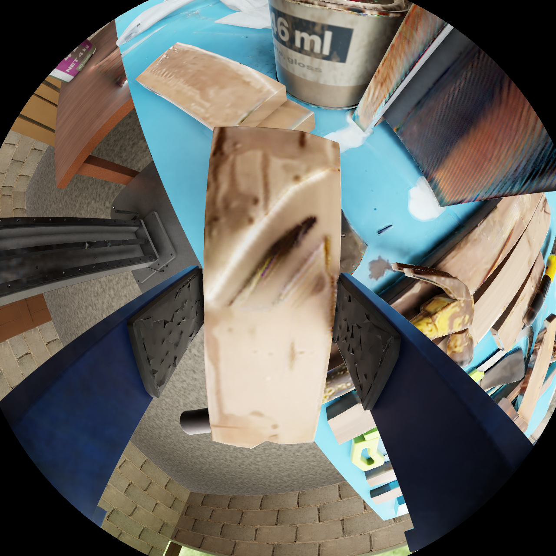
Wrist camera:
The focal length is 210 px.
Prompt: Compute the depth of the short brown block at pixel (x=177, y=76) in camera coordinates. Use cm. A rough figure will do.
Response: 11

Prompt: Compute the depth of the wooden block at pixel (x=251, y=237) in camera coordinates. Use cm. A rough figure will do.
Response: 8

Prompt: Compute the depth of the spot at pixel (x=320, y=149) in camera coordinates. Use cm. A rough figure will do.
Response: 8

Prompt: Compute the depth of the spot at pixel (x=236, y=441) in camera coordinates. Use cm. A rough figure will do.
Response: 8

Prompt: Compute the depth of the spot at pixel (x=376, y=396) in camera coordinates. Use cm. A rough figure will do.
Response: 4

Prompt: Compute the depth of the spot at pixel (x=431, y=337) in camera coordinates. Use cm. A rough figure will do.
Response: 13

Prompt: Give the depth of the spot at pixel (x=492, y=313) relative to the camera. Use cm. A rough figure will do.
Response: 15

